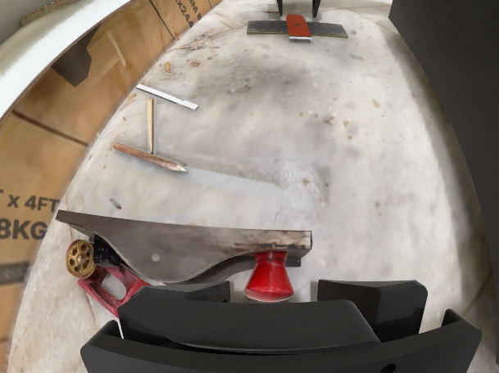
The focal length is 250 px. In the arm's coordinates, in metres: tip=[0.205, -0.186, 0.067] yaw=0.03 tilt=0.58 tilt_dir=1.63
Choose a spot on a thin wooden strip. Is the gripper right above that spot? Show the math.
Thin wooden strip: at (151, 126)
Spot straight below the gripper: (273, 293)
Offset right in the picture ≈ -0.125 m
Offset up in the picture ≈ 0.159 m
Picture right, in the arm's axes = (cos(yaw), sin(yaw)) = (cos(0.03), sin(0.03)) = (1.000, 0.030)
Picture up, in the arm's axes = (-sin(yaw), cos(yaw)) = (-0.030, 1.000)
Move = offset right × picture right + offset up × picture up = -0.125 × (1.000, 0.030) + 0.159 × (-0.030, 1.000) = (-0.130, 0.155) m
Goal = tip + move = (0.205, -0.186) + (-0.130, 0.155) = (0.075, -0.031) m
Length of the move = √((-0.130)² + 0.155²) = 0.202 m
Lined up (within 0.02 m)? 0.202 ≥ 0.02, so no
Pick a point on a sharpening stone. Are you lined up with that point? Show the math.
Sharpening stone: at (279, 29)
Spot straight below the gripper: (273, 293)
Offset right in the picture ≈ 0.019 m
Offset up in the picture ≈ 0.373 m
Picture right, in the arm's axes = (cos(yaw), sin(yaw)) = (cos(0.03), sin(0.03)) = (1.000, 0.030)
Picture up, in the arm's axes = (-sin(yaw), cos(yaw)) = (-0.030, 1.000)
Move = offset right × picture right + offset up × picture up = 0.019 × (1.000, 0.030) + 0.373 × (-0.030, 1.000) = (0.008, 0.374) m
Goal = tip + move = (0.205, -0.186) + (0.008, 0.374) = (0.213, 0.188) m
Length of the move = √(0.008² + 0.374²) = 0.374 m
Lined up (within 0.02 m)? 0.374 ≥ 0.02, so no
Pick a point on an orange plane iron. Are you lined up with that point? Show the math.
Orange plane iron: at (299, 24)
Spot straight below the gripper: (273, 293)
Offset right in the picture ≈ 0.053 m
Offset up in the picture ≈ 0.395 m
Picture right, in the arm's axes = (cos(yaw), sin(yaw)) = (cos(0.03), sin(0.03)) = (1.000, 0.030)
Picture up, in the arm's axes = (-sin(yaw), cos(yaw)) = (-0.030, 1.000)
Move = offset right × picture right + offset up × picture up = 0.053 × (1.000, 0.030) + 0.395 × (-0.030, 1.000) = (0.041, 0.397) m
Goal = tip + move = (0.205, -0.186) + (0.041, 0.397) = (0.246, 0.211) m
Length of the move = √(0.041² + 0.397²) = 0.399 m
Lined up (within 0.02 m)? 0.399 ≥ 0.02, so no
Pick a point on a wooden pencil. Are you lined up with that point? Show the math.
Wooden pencil: at (137, 153)
Spot straight below the gripper: (273, 293)
Offset right in the picture ≈ -0.127 m
Offset up in the picture ≈ 0.119 m
Picture right, in the arm's axes = (cos(yaw), sin(yaw)) = (cos(0.03), sin(0.03)) = (1.000, 0.030)
Picture up, in the arm's axes = (-sin(yaw), cos(yaw)) = (-0.030, 1.000)
Move = offset right × picture right + offset up × picture up = -0.127 × (1.000, 0.030) + 0.119 × (-0.030, 1.000) = (-0.131, 0.115) m
Goal = tip + move = (0.205, -0.186) + (-0.131, 0.115) = (0.074, -0.071) m
Length of the move = √((-0.131)² + 0.115²) = 0.174 m
Lined up (within 0.02 m)? 0.174 ≥ 0.02, so no
